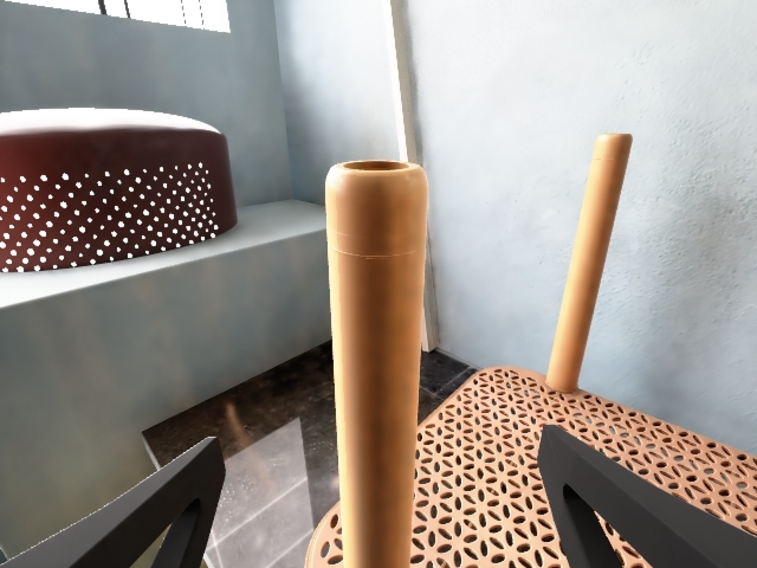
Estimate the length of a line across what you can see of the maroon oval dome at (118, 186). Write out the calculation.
Actual span ≈ 25.9 cm
Edge pixels: (118, 108), (118, 261)
Apparent span = 261 − 108 = 153 px
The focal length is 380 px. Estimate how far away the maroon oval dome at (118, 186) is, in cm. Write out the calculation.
Distance = focal length × actual span ÷ apparent span = 380 × 25.9 ÷ 153 = 64.3 cm
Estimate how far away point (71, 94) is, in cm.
76.2
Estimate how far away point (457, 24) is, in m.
0.653
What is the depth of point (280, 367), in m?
0.836
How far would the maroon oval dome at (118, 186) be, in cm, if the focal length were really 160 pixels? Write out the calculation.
Distance = focal length × actual span ÷ apparent span = 160 × 25.9 ÷ 153 = 27.1 cm
